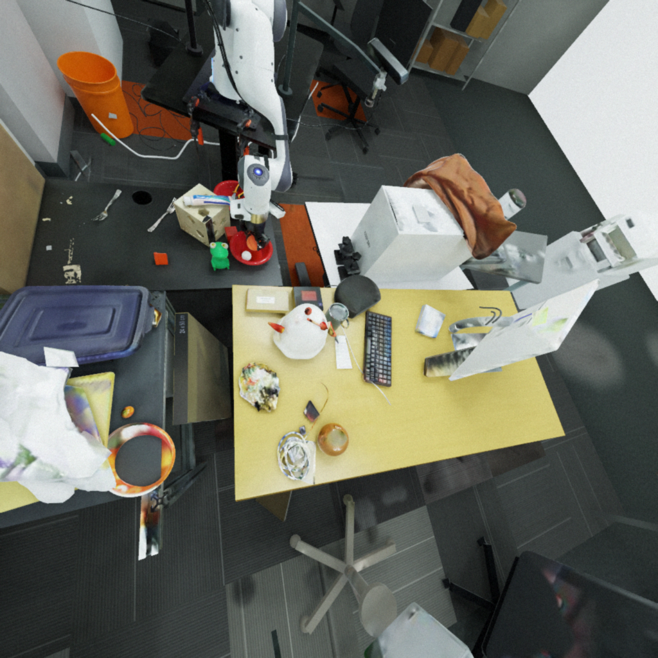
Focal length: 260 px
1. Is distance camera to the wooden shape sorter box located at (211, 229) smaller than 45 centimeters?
no
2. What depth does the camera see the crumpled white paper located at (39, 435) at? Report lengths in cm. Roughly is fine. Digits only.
58
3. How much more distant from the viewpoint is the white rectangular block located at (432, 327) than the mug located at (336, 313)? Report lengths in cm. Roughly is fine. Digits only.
24
